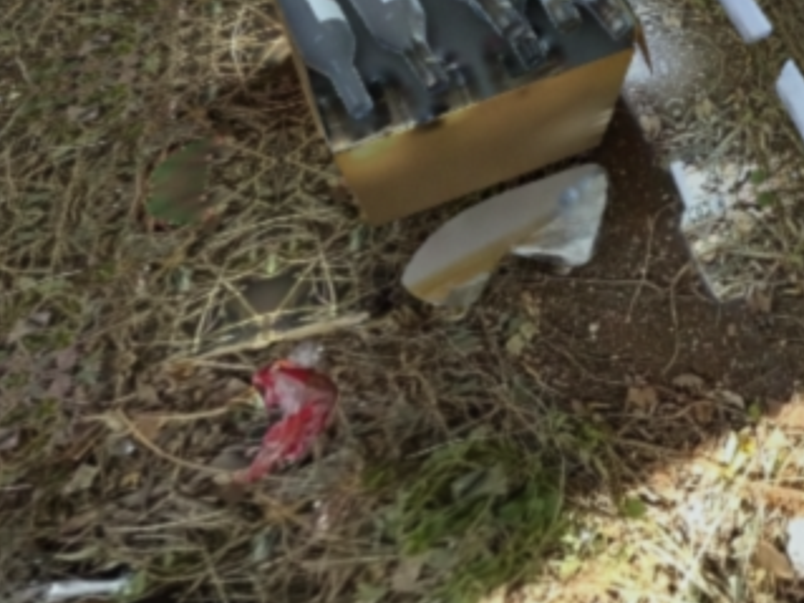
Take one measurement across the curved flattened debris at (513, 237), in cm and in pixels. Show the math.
Actual size ≈ 36.2 cm
Edges: (400, 279), (612, 202)
Apparent size = √((612 - 400)² + (279 - 202)²) = 226 px
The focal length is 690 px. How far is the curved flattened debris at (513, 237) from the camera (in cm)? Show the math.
Distance from the camera = focal length · actual size / apparent size = 690 · 36.2 / 226 = 110.5 cm
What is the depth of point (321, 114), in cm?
83.7
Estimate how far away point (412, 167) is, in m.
0.921
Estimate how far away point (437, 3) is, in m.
0.856
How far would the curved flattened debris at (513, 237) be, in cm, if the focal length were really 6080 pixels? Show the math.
Distance from the camera = focal length · actual size / apparent size = 6080 · 36.2 / 226 = 973.9 cm
